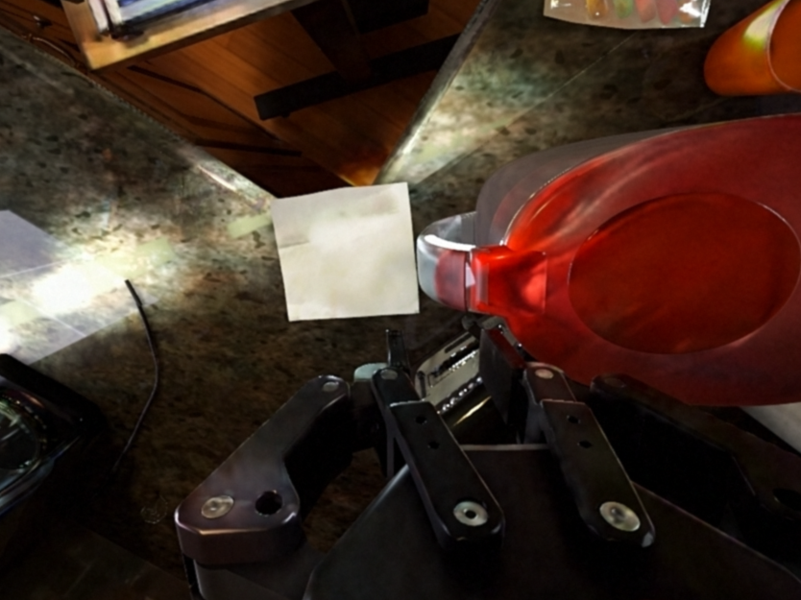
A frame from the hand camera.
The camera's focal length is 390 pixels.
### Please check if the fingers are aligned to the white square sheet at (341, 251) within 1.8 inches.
No

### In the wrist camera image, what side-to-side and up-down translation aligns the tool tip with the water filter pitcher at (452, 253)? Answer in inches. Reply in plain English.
The horizontal and vertical correction to target the water filter pitcher at (452, 253) is 0.5 inches to the right and 1.2 inches up.

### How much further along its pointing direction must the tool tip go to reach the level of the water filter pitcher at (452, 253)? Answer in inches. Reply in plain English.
Only counting the approach direction, the water filter pitcher at (452, 253) is forward of the fingertip plane by 2.0 inches.

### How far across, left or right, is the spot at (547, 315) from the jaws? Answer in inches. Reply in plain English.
Relative to the jaws, the side-to-side position of the spot at (547, 315) is 2.3 inches to the right.

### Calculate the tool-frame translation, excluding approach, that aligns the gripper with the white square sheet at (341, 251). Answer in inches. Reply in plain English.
To center the white square sheet at (341, 251) on the tool axis, the gripper moves 2.5 inches to the left and 0.7 inches down.

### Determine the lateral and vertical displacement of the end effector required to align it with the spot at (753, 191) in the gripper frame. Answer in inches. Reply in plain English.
To face the spot at (753, 191) head-on, the hand should translate 5.1 inches to the right and 2.6 inches up.

